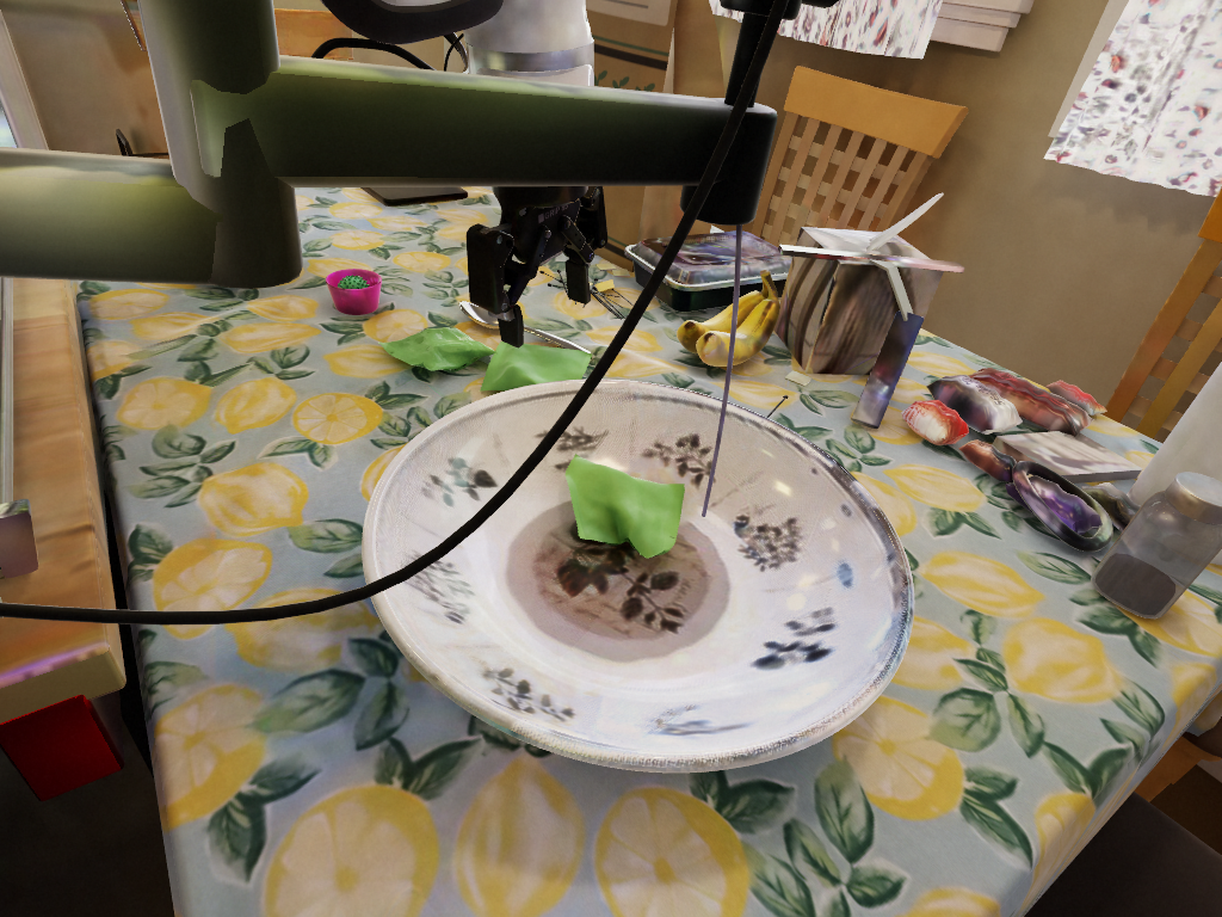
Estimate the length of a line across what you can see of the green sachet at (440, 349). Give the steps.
Actual size ≈ 11.0 cm
Opposite edges: (384, 349), (492, 349)
Apparent size = 492 - 384 = 108 px
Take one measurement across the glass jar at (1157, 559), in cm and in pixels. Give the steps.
Actual size ≈ 8.4 cm
Opposite edges: (1122, 607), (1189, 517)
Apparent size = √((1189 - 1122)² + (607 - 517)²) = 112 px
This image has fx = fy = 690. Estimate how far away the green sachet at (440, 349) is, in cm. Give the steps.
Distance = focal length · actual size / apparent size = 690 · 11.0 / 108 = 70.3 cm
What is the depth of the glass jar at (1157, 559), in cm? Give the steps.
Distance = focal length · actual size / apparent size = 690 · 8.4 / 112 = 51.8 cm
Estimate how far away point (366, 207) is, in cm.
106.6
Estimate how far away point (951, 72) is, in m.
1.35
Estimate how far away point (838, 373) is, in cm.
77.8
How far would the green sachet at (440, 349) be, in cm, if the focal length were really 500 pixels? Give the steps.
Distance = focal length · actual size / apparent size = 500 · 11.0 / 108 = 50.9 cm
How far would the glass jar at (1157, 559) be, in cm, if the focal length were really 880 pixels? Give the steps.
Distance = focal length · actual size / apparent size = 880 · 8.4 / 112 = 66.0 cm
